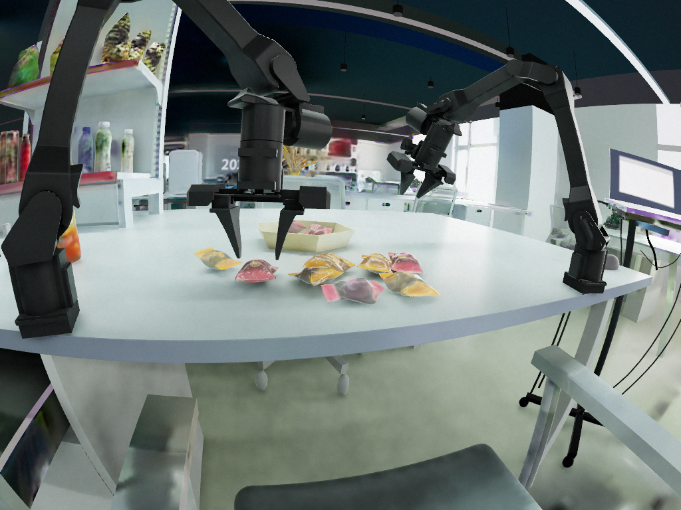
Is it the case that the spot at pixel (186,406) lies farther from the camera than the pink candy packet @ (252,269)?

No

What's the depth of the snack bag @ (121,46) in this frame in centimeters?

67.8 cm

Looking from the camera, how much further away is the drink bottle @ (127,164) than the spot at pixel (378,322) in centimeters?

62.0 cm

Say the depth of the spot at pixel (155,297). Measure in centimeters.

32.6 cm

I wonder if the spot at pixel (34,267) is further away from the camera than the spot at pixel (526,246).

No

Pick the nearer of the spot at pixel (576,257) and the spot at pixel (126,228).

The spot at pixel (576,257)

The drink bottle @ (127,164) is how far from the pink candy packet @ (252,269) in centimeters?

94.5 cm

